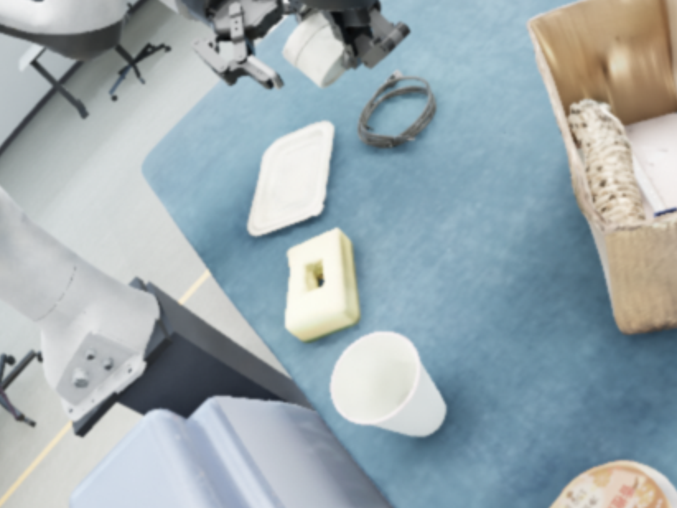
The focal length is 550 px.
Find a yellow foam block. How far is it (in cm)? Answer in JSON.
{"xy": [322, 310], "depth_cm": 53.0}
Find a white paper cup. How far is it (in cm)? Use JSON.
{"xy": [379, 363], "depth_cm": 43.3}
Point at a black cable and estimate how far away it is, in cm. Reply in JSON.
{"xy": [371, 106], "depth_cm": 75.0}
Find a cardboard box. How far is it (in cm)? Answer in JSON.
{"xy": [649, 53], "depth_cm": 42.7}
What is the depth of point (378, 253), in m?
0.590
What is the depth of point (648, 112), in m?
0.475
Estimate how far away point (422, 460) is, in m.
0.416
